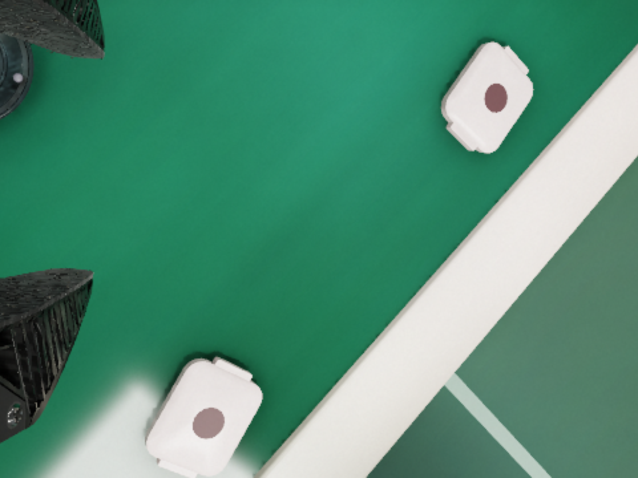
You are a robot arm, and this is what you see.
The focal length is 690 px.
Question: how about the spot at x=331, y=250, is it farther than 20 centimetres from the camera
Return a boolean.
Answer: True

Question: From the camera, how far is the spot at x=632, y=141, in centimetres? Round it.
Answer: 37 centimetres, roughly.

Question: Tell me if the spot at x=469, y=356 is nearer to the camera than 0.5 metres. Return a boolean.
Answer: True

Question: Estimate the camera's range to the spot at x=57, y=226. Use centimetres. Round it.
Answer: Depth: 26 centimetres.

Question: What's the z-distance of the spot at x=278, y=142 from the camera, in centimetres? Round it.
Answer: I'd say 29 centimetres.

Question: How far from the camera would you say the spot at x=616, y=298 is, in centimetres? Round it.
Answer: That's 38 centimetres.

